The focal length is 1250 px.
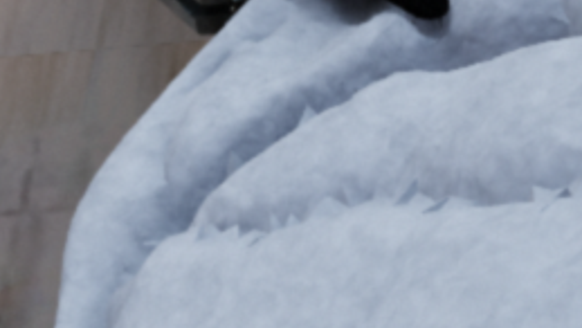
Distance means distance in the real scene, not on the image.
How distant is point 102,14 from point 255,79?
1.43m

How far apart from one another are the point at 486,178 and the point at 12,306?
44.76 inches

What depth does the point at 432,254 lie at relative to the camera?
19.1 cm

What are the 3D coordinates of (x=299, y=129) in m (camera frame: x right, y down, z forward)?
(0.002, -0.007, 0.241)

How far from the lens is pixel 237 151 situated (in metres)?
0.26

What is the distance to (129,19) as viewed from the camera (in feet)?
5.41

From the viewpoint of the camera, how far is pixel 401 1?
24.8cm

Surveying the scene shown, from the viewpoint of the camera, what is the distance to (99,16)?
5.444ft

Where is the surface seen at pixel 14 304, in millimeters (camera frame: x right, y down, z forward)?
(-288, 146, 1288)

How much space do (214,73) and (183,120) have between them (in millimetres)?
17

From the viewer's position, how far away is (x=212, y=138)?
25.7 centimetres

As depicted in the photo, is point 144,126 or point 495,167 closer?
point 495,167

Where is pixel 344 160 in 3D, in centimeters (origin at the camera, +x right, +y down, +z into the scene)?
(1.0, -0.1, 22.7)

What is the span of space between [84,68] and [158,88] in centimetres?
11.3

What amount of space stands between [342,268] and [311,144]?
0.04 m

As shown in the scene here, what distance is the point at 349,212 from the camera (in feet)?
0.72

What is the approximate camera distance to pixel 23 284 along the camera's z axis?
130.8cm

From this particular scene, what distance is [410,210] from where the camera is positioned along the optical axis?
0.21m

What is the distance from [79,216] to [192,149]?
0.03 m
